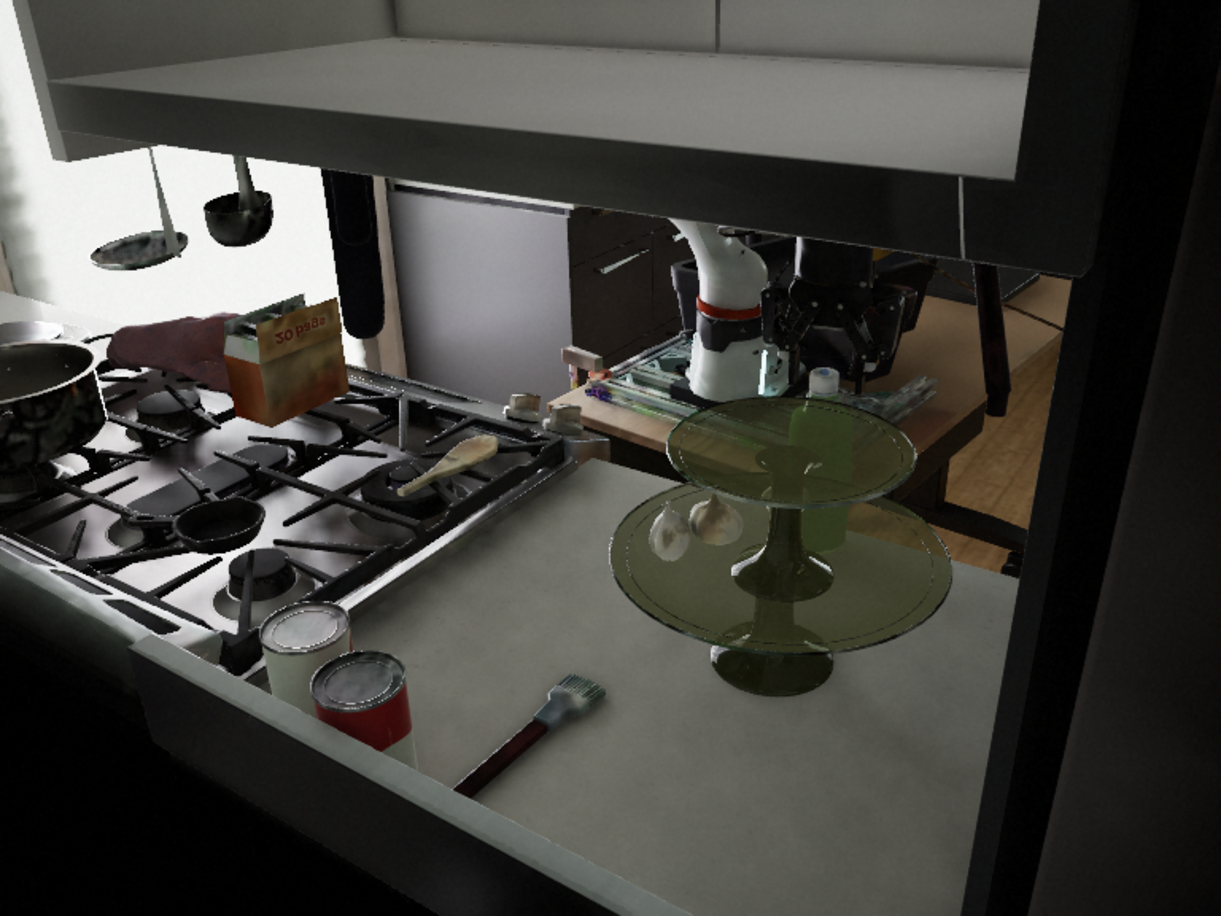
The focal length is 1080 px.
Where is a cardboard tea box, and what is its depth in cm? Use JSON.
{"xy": [290, 355], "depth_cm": 140.4}
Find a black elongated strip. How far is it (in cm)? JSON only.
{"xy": [361, 272], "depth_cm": 94.8}
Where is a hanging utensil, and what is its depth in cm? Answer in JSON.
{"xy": [118, 256], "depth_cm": 86.6}
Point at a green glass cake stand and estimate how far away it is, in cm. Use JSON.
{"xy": [849, 460], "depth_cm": 89.0}
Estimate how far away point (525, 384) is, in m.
2.998
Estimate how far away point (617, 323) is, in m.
3.073
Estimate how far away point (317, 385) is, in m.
1.456
